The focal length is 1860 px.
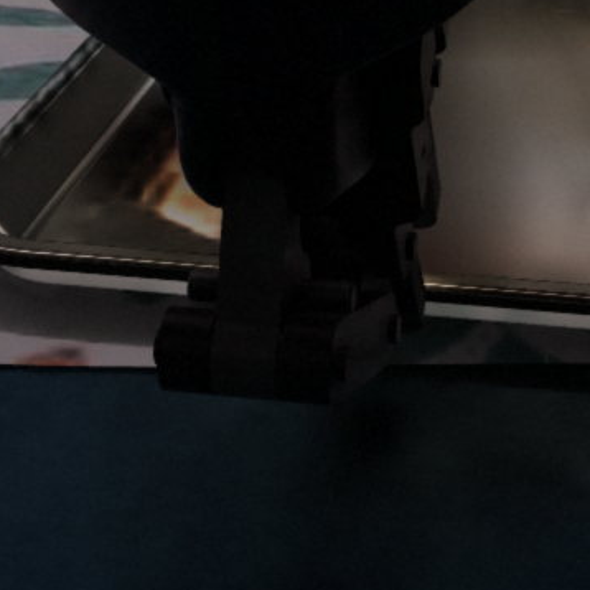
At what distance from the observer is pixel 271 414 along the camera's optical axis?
1.172 feet

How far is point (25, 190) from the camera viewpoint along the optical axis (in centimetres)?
42.8

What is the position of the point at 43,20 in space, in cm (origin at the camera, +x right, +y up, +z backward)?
(-7.6, 8.3, -56.0)

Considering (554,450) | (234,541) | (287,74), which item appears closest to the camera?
(287,74)

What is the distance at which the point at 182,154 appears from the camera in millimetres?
249

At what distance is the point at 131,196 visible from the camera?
43.7 cm

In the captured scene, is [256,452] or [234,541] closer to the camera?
[234,541]

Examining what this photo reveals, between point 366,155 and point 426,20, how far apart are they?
1.84 inches

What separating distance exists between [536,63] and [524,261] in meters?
0.124

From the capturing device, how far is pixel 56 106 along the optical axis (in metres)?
0.459

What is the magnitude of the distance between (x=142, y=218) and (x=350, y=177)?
172 mm

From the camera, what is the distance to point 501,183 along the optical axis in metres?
0.440

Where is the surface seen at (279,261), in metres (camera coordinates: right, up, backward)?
(-0.002, 0.005, -0.251)

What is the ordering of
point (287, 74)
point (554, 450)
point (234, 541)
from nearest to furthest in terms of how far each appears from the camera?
point (287, 74) → point (234, 541) → point (554, 450)

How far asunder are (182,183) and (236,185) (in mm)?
193

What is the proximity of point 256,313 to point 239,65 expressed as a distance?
4.0 cm

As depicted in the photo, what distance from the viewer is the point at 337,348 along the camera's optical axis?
25.4 centimetres

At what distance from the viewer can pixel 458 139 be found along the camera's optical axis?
0.465 m

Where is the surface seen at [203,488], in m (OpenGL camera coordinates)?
(-0.016, -0.035, -0.335)

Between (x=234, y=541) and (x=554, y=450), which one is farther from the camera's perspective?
(x=554, y=450)

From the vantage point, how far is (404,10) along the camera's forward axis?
0.731 feet

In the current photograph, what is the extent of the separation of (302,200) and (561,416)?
4.85 inches

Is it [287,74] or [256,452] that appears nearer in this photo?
[287,74]
